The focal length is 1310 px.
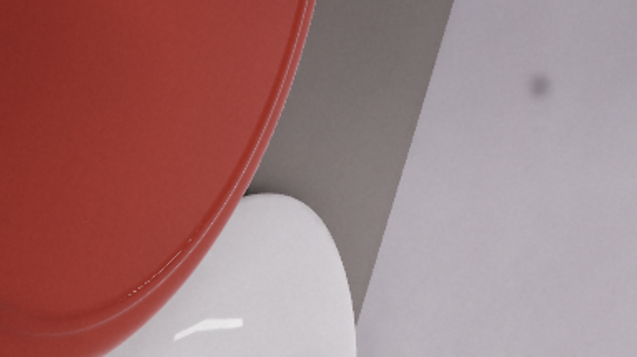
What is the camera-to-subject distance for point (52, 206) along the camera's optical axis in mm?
218

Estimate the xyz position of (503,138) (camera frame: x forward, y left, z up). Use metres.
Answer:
(0.455, -0.064, 0.014)

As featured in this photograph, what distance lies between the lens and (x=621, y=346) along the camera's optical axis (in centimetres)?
43.2

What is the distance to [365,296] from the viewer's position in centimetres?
46.0

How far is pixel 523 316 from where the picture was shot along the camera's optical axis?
44.4 cm

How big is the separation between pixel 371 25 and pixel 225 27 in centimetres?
14.2

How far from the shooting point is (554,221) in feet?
1.46

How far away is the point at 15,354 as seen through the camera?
0.22 m

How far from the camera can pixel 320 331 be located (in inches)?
13.98

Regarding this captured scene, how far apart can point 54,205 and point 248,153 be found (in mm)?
72

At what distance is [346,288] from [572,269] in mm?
91

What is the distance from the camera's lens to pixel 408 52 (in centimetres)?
43.3

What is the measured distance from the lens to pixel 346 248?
428 mm

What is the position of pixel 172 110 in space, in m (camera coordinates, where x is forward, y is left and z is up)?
(0.248, 0.027, 0.013)

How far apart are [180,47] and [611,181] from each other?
23.4 cm

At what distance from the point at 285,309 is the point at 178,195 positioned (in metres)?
0.08

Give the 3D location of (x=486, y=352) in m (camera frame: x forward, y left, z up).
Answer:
(0.446, -0.058, -0.060)
